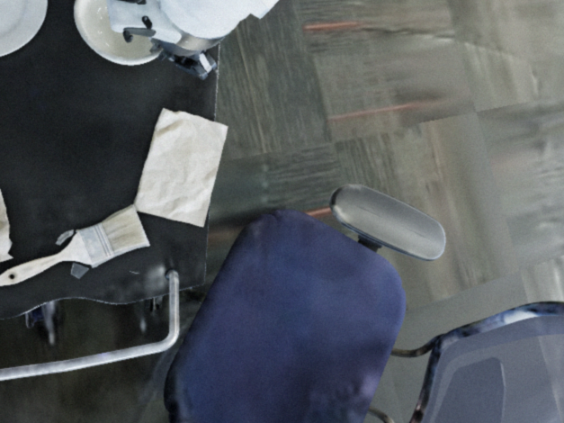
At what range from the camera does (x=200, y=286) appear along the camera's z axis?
1.48 m

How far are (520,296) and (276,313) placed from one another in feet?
3.82

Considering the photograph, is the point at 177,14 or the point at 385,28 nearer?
the point at 177,14

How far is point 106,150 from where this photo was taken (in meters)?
0.76

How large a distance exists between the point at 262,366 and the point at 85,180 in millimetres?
524

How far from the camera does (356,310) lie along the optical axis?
1.11 meters

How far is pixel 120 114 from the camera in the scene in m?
0.77

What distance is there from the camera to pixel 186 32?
499mm

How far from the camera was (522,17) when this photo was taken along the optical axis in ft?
6.40

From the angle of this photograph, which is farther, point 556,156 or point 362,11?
point 556,156

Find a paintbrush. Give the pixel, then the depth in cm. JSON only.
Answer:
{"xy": [110, 237], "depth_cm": 73.2}

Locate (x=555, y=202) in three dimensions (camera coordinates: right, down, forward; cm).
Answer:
(106.2, -3.3, 190.2)

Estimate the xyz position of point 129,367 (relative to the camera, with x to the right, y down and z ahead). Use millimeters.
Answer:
(-410, 422, 1407)

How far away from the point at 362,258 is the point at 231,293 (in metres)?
0.30

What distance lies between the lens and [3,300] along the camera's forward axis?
2.293 ft

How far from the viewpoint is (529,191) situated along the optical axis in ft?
6.14

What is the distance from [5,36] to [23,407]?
990 millimetres

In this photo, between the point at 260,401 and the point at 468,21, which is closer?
the point at 260,401
